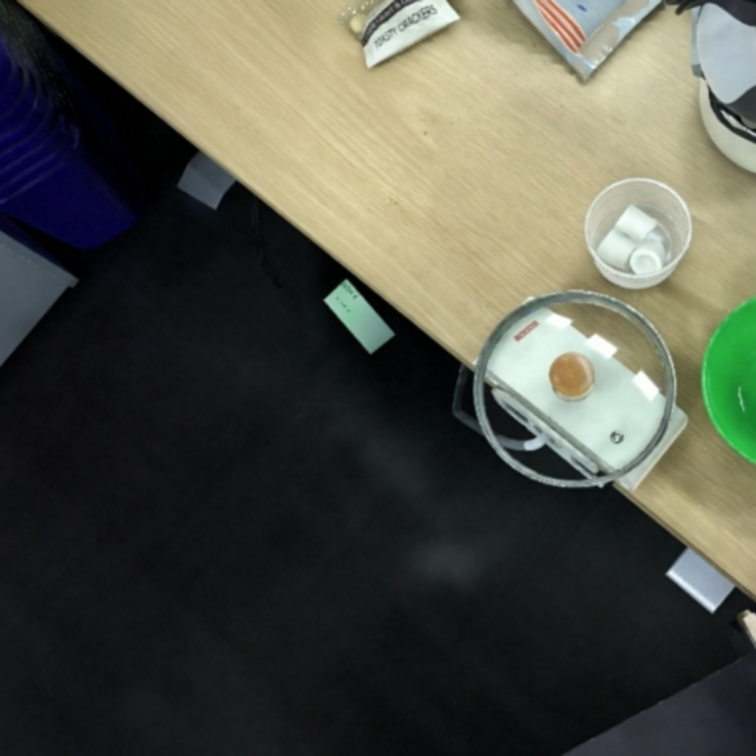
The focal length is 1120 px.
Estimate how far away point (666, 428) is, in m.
0.910
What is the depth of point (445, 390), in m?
1.777
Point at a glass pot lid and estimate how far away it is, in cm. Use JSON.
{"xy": [534, 394], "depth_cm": 91.7}
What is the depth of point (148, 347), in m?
1.857
